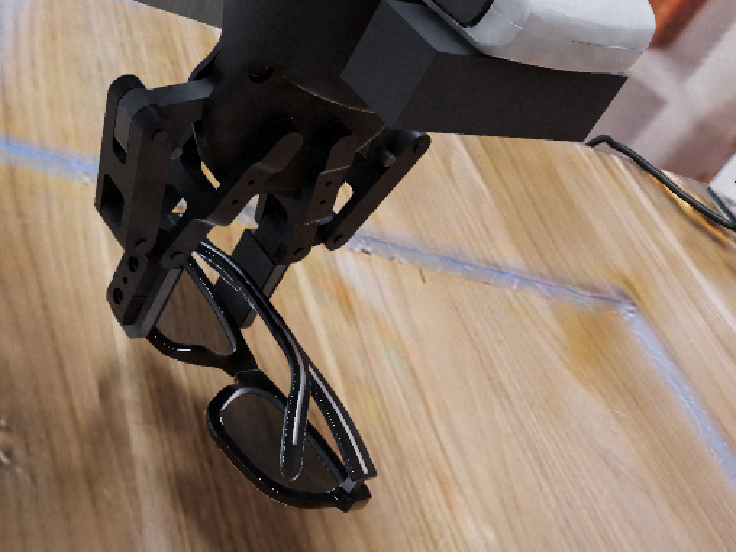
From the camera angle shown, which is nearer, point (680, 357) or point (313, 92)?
point (313, 92)

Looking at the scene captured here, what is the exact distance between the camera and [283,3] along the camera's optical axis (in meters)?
0.358

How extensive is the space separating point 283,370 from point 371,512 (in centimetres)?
8.2

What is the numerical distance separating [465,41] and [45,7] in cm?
44.8

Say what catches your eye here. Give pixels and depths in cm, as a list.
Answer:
- black glasses [249, 406]: 43.8 cm

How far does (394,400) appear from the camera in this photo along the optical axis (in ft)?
1.841

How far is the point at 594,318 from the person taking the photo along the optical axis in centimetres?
72.5

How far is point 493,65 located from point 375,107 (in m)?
0.034

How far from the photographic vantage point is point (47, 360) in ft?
1.533

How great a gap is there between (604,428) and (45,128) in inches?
13.09

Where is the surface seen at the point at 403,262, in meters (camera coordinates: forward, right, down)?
(0.666, 0.020, -0.007)

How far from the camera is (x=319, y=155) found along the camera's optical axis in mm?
414

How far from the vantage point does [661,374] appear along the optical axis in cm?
70.9

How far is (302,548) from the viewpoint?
1.497ft

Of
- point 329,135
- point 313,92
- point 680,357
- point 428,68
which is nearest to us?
point 428,68

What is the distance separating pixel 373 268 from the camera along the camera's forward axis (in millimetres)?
646

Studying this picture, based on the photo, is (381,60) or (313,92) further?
(313,92)

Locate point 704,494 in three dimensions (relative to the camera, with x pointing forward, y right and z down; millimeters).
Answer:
(629, 174, 114)
